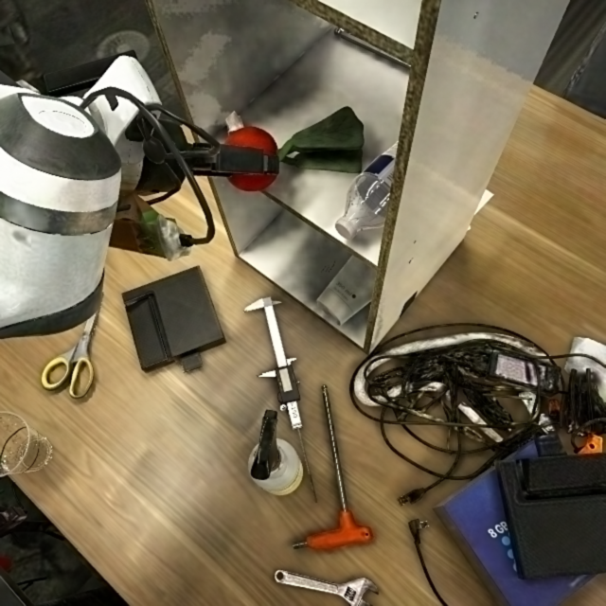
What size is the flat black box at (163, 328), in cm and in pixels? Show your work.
Actual size ≈ 14.8 cm
Edges: (133, 339), (215, 310)
Size in pixels = √((215 − 133)² + (339 − 310)²) = 87 px
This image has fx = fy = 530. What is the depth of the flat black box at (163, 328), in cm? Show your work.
Distance from the camera = focal length × actual size / size in pixels = 530 × 14.8 / 87 = 90.2 cm
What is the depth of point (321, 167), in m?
0.661
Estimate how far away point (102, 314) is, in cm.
95.0
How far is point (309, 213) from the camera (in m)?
0.643
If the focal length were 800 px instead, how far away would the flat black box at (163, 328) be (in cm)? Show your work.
Distance from the camera = focal length × actual size / size in pixels = 800 × 14.8 / 87 = 136.1 cm
